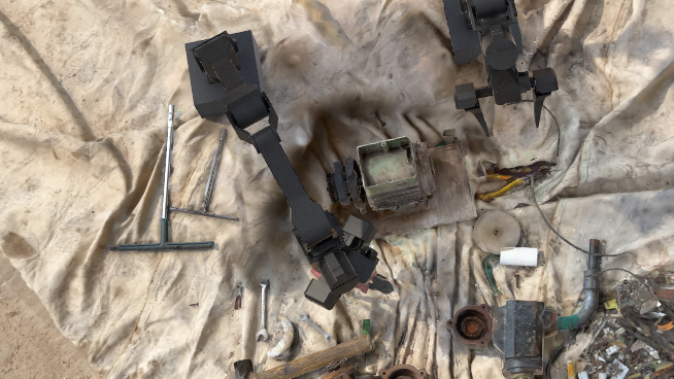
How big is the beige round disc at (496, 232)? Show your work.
True span ≈ 9.3 cm
Opposite edges: (474, 232), (520, 232)
Apparent span = 520 - 474 = 46 px
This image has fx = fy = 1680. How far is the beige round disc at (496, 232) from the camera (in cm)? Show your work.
Distance from the camera = focal length * true span / apparent span = 1680 * 9.3 / 46 = 339.7 cm
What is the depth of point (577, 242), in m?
3.34
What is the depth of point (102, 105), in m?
3.56
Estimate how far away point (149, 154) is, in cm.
347.4
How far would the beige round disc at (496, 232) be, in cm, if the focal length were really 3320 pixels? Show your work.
Distance from the camera = focal length * true span / apparent span = 3320 * 9.3 / 46 = 671.2 cm
